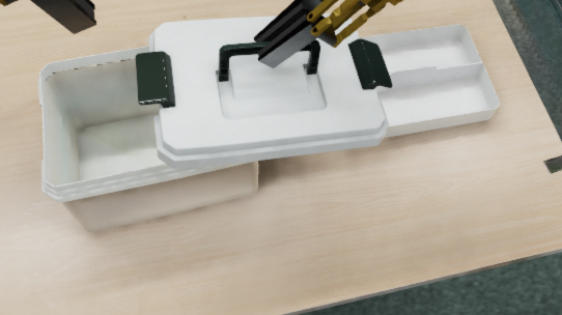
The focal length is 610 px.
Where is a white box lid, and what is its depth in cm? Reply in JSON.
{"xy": [200, 83], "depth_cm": 63.2}
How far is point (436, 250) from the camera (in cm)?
77.2
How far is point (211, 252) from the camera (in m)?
0.743
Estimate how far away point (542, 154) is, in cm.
86.6
